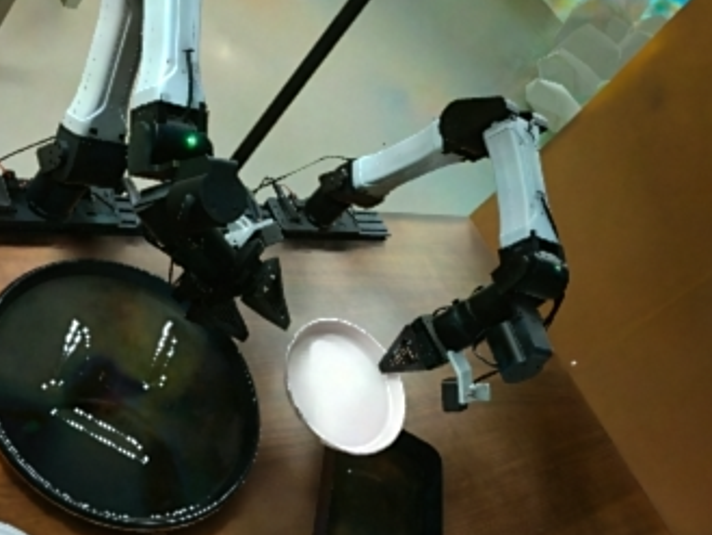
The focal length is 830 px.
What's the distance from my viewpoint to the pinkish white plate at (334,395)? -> roughly 42.8 inches
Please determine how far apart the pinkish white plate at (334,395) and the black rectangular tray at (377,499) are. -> roughly 6.9 inches
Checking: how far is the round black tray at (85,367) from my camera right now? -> roughly 38.9 inches
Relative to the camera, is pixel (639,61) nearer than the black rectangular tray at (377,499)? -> no
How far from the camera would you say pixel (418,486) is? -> roughly 48.3 inches
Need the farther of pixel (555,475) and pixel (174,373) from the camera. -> pixel (555,475)
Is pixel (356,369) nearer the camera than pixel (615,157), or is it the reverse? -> pixel (356,369)
